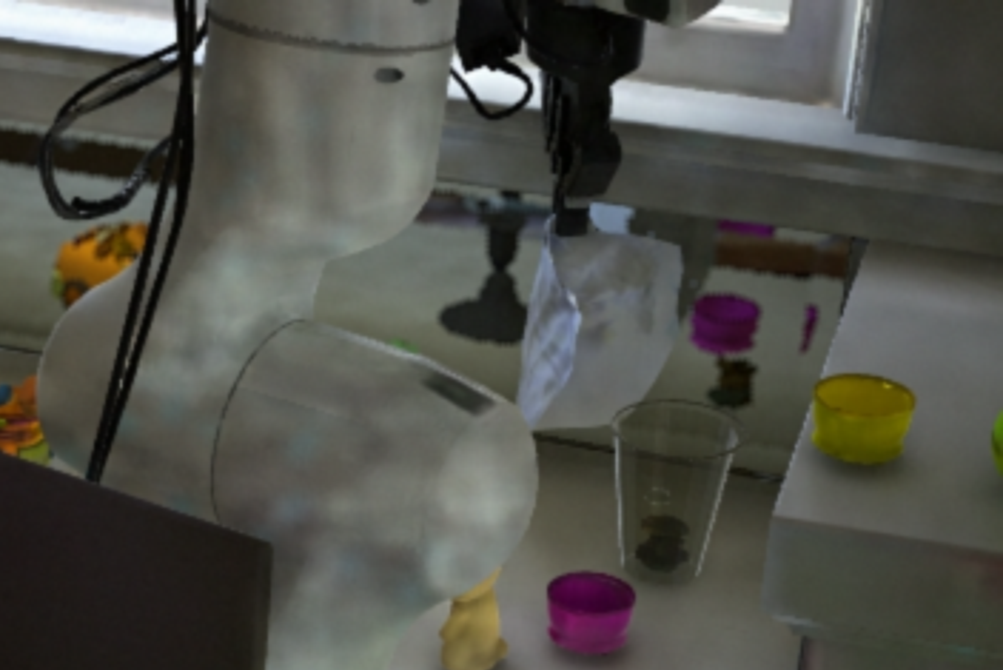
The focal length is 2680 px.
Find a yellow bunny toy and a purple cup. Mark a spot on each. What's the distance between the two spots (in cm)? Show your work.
Yellow bunny toy: at (474, 642), depth ≈ 173.4 cm
Purple cup: at (582, 614), depth ≈ 175.0 cm
Difference in the image plane ≈ 7.4 cm
Depth difference = 175.0 - 173.4 = 1.6 cm
Straight-line distance = √(difference in the image plane² + depth difference²) = √(7.4² + 1.6²) = 7.6 cm
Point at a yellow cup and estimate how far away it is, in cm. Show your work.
Position in the image: (867, 434)
Edge pixels: (814, 419), (911, 419)
Apparent size = 911 - 814 = 97 px
Actual size ≈ 5.4 cm
Depth = focal length · actual size / apparent size = 2680 · 5.4 / 97 = 149.2 cm
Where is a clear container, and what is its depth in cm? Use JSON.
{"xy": [659, 517], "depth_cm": 182.9}
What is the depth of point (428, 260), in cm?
200.0
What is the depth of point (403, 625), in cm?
124.6
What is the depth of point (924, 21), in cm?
179.9
